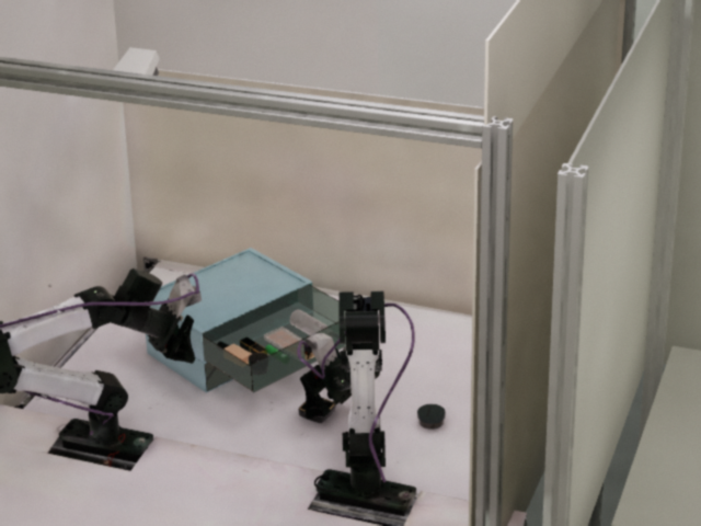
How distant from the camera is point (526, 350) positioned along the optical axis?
3.054 metres

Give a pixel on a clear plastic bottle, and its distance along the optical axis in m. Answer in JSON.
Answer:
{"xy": [305, 319], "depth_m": 3.632}

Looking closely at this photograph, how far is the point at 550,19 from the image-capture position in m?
2.771

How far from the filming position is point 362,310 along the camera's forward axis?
3137mm

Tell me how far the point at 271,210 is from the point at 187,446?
30.42 inches

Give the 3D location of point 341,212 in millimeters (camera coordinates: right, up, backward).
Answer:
(-23, 126, -3886)

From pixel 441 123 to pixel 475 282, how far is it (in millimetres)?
285

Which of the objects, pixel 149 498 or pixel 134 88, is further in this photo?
pixel 149 498

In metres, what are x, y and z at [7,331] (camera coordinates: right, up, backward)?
(-0.697, -0.139, -3.194)

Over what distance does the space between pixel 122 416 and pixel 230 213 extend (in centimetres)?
69.9

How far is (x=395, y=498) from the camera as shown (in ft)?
10.502

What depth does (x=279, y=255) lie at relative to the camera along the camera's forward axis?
13.162 feet

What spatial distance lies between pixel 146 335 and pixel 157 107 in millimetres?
592

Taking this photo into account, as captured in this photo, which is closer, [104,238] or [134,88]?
[134,88]

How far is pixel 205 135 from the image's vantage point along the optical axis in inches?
154.07

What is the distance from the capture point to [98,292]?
327.8 centimetres

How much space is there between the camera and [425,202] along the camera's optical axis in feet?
12.437

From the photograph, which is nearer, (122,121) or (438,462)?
(438,462)
